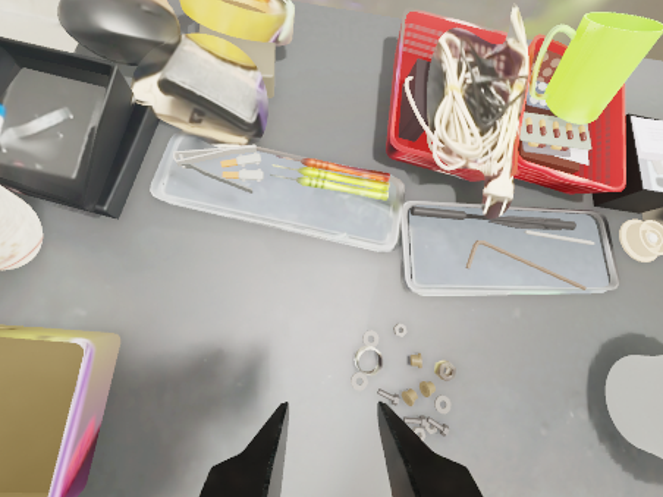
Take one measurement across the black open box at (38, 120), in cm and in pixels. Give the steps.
True size ≈ 12.2 cm
Edge pixels: (12, 188), (65, 51)
Size in pixels = √((65 − 12)² + (188 − 51)²) = 147 px
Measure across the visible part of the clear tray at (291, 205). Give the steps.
True size ≈ 25.4 cm
Edge pixels: (160, 163), (401, 217)
Size in pixels = √((401 − 160)² + (217 − 163)²) = 247 px
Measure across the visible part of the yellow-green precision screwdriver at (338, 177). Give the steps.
True size ≈ 12.4 cm
Edge pixels: (273, 165), (388, 187)
Size in pixels = √((388 − 273)² + (187 − 165)²) = 117 px
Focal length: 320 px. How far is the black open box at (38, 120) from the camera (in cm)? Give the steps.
Depth = focal length × true size ÷ size in pixels = 320 × 12.2 ÷ 147 = 26.6 cm
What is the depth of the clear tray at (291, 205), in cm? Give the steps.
Depth = focal length × true size ÷ size in pixels = 320 × 25.4 ÷ 247 = 32.9 cm
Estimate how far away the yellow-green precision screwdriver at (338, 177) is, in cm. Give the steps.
Depth = focal length × true size ÷ size in pixels = 320 × 12.4 ÷ 117 = 33.9 cm
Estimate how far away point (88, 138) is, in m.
0.296
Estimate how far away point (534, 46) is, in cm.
36.6
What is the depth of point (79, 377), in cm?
22.9
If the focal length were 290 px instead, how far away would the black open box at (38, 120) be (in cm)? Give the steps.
Depth = focal length × true size ÷ size in pixels = 290 × 12.2 ÷ 147 = 24.1 cm
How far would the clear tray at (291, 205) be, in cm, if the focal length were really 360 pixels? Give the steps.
Depth = focal length × true size ÷ size in pixels = 360 × 25.4 ÷ 247 = 37.0 cm
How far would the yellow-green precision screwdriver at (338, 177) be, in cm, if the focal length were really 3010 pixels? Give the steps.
Depth = focal length × true size ÷ size in pixels = 3010 × 12.4 ÷ 117 = 319.0 cm
